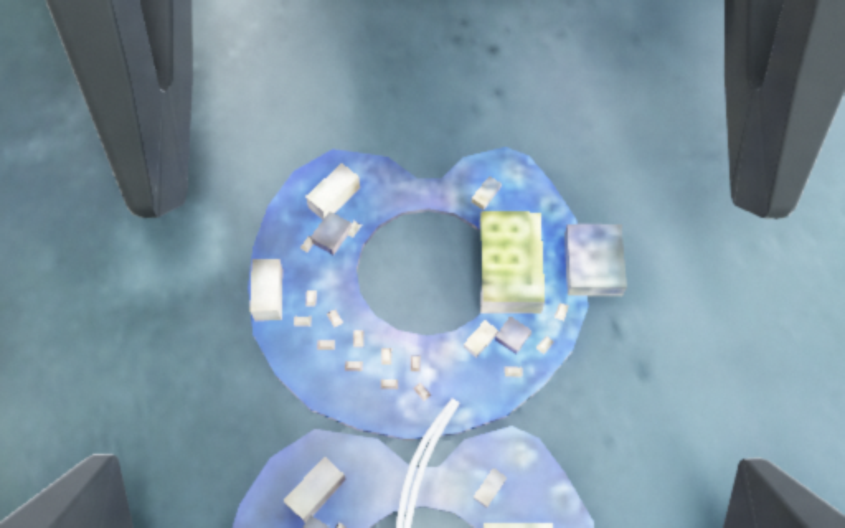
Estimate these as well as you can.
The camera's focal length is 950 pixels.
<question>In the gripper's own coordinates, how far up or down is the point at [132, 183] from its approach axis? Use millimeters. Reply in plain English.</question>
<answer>The up/down offset of the point at [132, 183] from the tool axis, in the gripper frame, is 33 millimeters up.</answer>
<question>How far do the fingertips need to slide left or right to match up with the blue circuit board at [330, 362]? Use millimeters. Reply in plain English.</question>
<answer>Seen from the wrist camera, the blue circuit board at [330, 362] is offset from the fingertips by 13 millimeters left.</answer>
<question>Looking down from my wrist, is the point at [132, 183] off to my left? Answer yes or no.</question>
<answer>Yes.</answer>
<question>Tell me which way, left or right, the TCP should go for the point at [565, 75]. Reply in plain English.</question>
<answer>To line up with the point at [565, 75], the gripper must shift right.</answer>
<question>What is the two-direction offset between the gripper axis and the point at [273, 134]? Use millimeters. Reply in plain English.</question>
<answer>Aligning the claw with the point at [273, 134] in the gripper's own frame takes 24 millimeters left and 22 millimeters up.</answer>
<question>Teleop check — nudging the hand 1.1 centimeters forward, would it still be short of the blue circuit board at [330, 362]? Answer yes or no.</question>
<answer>Yes.</answer>
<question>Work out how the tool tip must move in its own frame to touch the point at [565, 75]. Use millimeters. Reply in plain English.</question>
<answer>In the gripper frame, the offset from the fingertips to the point at [565, 75] is 22 millimeters right, 28 millimeters up and 65 millimeters forward.</answer>
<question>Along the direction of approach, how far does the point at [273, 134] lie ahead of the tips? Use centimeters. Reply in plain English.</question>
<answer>Projected onto the approach axis, the distance from the fingertips to the point at [273, 134] comes to 5.6 centimeters.</answer>
